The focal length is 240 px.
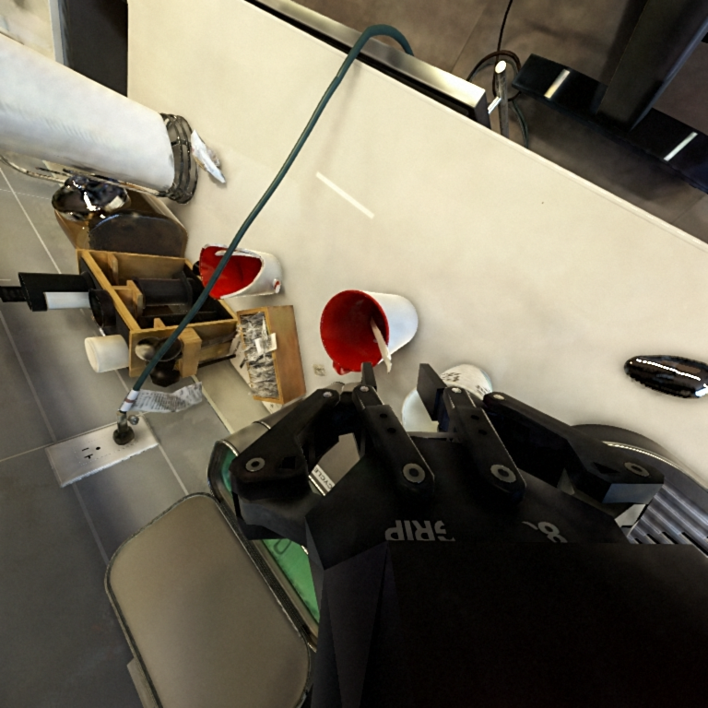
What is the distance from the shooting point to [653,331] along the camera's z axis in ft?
0.72

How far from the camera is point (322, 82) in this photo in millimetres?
335

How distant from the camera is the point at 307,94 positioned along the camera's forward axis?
1.149 feet

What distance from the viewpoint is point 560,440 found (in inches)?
3.62

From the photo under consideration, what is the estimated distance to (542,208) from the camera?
0.24m

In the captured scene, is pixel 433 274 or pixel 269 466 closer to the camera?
pixel 269 466

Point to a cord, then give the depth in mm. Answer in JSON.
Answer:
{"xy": [383, 30], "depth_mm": 300}

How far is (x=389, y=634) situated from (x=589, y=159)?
49.91 inches

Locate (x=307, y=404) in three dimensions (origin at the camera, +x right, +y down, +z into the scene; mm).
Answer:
(-21, 22, 107)

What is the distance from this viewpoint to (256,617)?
25.7 centimetres

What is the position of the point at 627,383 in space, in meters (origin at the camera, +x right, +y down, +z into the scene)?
(0.267, 0.029, 0.234)

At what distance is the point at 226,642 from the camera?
0.24 m

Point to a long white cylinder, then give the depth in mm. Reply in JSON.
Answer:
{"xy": [107, 140], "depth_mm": 416}

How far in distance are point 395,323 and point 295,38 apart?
44.5 centimetres

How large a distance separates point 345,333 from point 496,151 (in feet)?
0.83

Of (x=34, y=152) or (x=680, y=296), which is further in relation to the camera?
(x=34, y=152)

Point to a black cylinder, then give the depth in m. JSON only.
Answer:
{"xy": [41, 288], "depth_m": 0.415}

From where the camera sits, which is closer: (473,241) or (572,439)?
(572,439)

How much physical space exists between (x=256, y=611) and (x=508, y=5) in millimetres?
1663

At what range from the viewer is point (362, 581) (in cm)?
4.0
